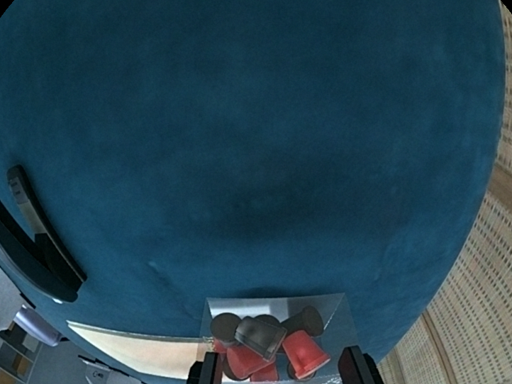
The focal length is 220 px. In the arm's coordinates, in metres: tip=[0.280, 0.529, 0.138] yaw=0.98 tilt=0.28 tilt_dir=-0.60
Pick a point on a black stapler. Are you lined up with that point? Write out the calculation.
Black stapler: pixel (57, 272)
Going straight down, the gripper lands at: (277, 277)
Offset right in the picture ≈ -0.177 m
Offset up in the picture ≈ 0.009 m
Picture right, in the arm's axes = (cos(yaw), sin(yaw)) = (cos(0.98), sin(0.98)) = (0.557, 0.830)
Picture up, in the arm's axes = (-sin(yaw), cos(yaw)) = (-0.830, 0.557)
Move = offset right × picture right + offset up × picture up = -0.177 × (0.557, 0.830) + 0.009 × (-0.830, 0.557) = (-0.106, -0.142) m
New position = tip + move = (0.280, 0.529) + (-0.106, -0.142) = (0.174, 0.387) m
Distance to move = √((-0.106)² + (-0.142)²) = 0.177 m
Lined up (within 0.02 m)? 0.177 ≥ 0.02, so no
